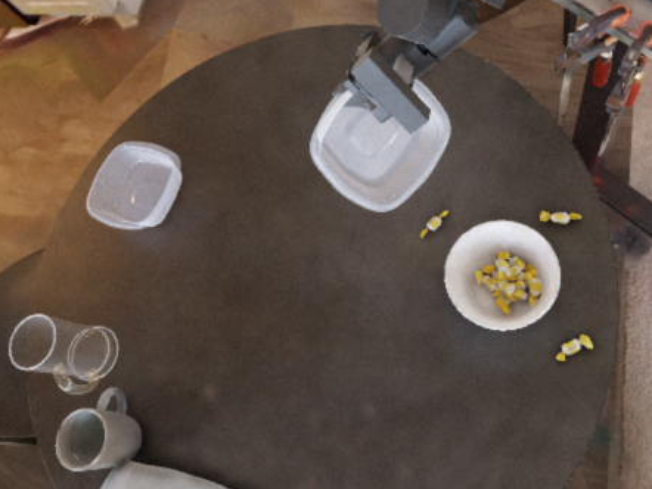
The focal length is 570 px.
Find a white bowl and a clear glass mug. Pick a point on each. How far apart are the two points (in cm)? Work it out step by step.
White bowl: at (480, 251), depth ≈ 89.8 cm
Clear glass mug: at (73, 343), depth ≈ 93.0 cm
Offset across the image ≈ 67.2 cm
Depth offset = 93.0 - 89.8 = 3.2 cm
Straight-line distance = sqrt(offset across the image^2 + depth offset^2) = sqrt(67.2^2 + 3.2^2) = 67.3 cm
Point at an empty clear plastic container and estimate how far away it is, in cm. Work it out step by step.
Position in the image: (133, 198)
Edge pixels: (115, 227), (156, 144)
Size in pixels = sqrt((156 - 115)^2 + (227 - 144)^2) = 93 px
Real size ≈ 17.8 cm
Depth = focal length * real size / size in pixels = 570 * 17.8 / 93 = 109.1 cm
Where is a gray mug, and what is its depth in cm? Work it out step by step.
Position in the image: (112, 430)
Edge pixels: (82, 408), (110, 466)
Size in pixels = sqrt((110 - 82)^2 + (466 - 408)^2) = 64 px
Real size ≈ 9.9 cm
Depth = focal length * real size / size in pixels = 570 * 9.9 / 64 = 88.2 cm
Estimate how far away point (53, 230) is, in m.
1.17
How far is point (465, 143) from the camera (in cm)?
99.6
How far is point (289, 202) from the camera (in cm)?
104.6
